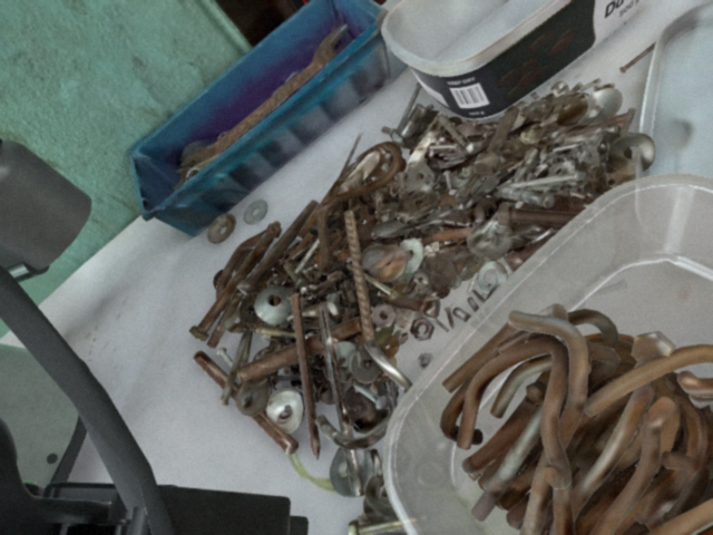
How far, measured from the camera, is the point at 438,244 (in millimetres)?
379

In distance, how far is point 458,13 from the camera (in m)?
0.457

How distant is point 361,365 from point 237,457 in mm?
120

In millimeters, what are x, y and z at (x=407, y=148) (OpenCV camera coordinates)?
(43, -100, 433)

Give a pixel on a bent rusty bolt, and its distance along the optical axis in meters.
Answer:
(550, 397), 0.211 meters

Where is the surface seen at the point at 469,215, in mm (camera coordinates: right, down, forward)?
(82, -37, 372)

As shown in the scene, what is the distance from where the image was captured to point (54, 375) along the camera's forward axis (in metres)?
0.124

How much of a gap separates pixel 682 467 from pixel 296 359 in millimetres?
240

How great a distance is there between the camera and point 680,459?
0.209 m

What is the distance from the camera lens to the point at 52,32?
0.455 metres

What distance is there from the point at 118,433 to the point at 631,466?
21.7 cm

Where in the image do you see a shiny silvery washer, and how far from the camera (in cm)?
(284, 422), 36.1 cm

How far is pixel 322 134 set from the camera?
1.641 ft

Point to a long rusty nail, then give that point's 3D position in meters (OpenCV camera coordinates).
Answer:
(309, 391), at (-0.032, 0.085, 0.351)

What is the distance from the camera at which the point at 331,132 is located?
50.0 centimetres

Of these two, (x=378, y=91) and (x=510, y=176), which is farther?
(x=378, y=91)

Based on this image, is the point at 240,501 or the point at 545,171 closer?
the point at 240,501

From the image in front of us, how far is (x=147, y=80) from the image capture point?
0.514 m

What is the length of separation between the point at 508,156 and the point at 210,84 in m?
0.330

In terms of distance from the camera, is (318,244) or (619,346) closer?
(619,346)
